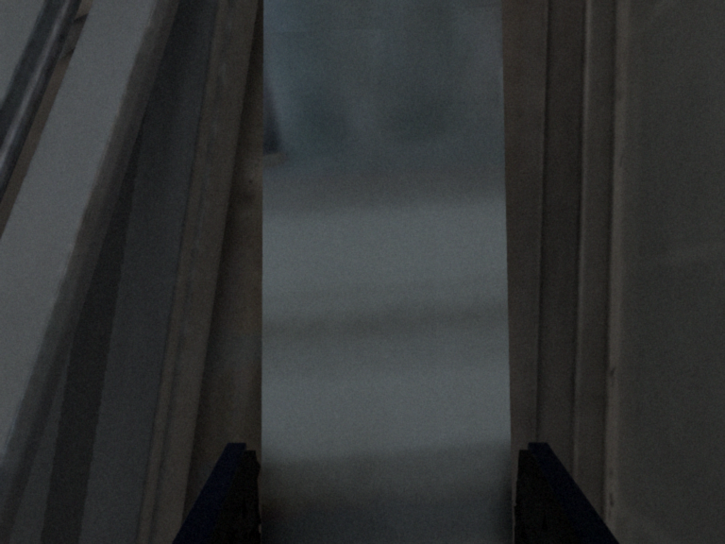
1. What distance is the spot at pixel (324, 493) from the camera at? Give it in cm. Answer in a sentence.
The spot at pixel (324, 493) has a depth from the camera of 12.9 cm.
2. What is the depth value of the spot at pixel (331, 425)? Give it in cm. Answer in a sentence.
The spot at pixel (331, 425) lies at roughly 13.0 cm from the camera.
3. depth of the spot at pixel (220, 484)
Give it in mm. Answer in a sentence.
The range from the camera to the spot at pixel (220, 484) is 110 mm.
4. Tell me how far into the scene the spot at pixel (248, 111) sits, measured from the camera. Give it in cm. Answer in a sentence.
The spot at pixel (248, 111) lies at roughly 35.7 cm from the camera.
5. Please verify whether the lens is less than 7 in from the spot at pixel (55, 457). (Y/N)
N
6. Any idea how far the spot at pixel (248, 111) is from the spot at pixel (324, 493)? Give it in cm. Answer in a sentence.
The direct distance between the spot at pixel (248, 111) and the spot at pixel (324, 493) works out to 26.9 cm.
